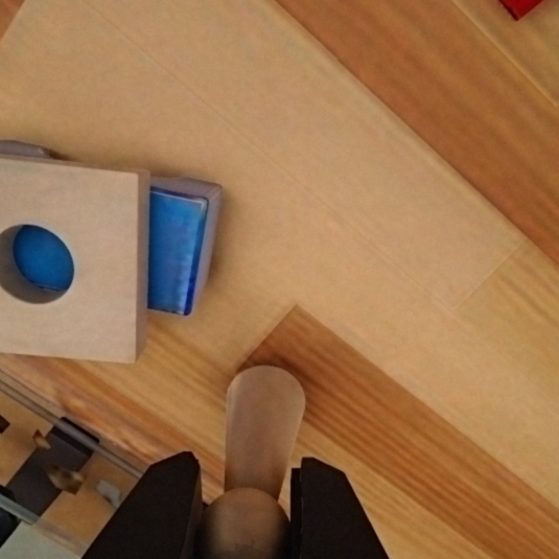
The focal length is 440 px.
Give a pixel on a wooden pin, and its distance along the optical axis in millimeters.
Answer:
(257, 438), 107 millimeters

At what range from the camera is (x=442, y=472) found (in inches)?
6.16

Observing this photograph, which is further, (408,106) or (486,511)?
(486,511)

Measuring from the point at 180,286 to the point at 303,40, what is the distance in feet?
0.24

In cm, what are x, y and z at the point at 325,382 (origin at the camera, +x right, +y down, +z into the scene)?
(1.5, 3.4, 14.6)

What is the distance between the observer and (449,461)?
0.15 meters

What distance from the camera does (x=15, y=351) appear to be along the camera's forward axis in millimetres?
100

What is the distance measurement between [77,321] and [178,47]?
0.245ft

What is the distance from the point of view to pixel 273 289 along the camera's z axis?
0.445 feet

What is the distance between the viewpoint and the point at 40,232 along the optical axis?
3.96 inches

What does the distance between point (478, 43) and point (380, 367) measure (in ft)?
0.32

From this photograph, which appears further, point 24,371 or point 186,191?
point 24,371

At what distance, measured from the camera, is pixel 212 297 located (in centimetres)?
13.7

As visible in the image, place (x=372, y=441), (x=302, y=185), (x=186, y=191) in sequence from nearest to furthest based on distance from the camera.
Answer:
(x=186, y=191)
(x=302, y=185)
(x=372, y=441)

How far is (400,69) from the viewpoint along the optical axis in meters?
0.12

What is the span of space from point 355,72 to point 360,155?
0.071 feet

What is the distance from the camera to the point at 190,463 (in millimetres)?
95

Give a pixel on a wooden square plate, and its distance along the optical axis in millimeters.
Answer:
(63, 190), 89 millimeters

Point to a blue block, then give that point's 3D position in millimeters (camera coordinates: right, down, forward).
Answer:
[173, 217], at (-24, -14, 100)

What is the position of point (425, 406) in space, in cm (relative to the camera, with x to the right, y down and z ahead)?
(4.9, 4.2, 14.8)
